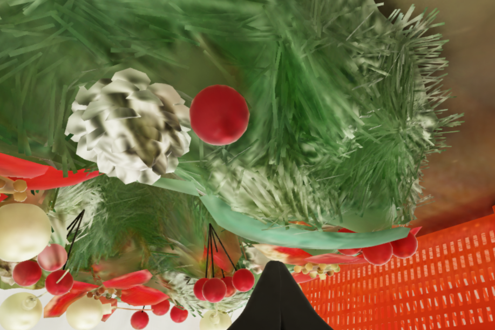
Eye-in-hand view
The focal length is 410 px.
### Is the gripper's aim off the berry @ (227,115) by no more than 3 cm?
nope

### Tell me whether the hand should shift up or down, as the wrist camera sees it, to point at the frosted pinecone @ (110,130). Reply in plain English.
To aim directly at the frosted pinecone @ (110,130), the end effector must shift, in its own camera frame, up.

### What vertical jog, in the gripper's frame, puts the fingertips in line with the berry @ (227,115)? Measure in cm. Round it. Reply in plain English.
For the arm to point straight at the berry @ (227,115), its up/down shift in the gripper's own frame is 4 cm up.

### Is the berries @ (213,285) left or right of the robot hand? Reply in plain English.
To center on the berries @ (213,285), the arm must translate left.

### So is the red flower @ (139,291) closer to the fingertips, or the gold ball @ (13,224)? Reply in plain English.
Of the red flower @ (139,291) and the gold ball @ (13,224), the one with less distance to the fingertips is the gold ball.

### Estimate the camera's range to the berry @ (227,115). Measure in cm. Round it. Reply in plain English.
The scene depth at the berry @ (227,115) is 11 cm.

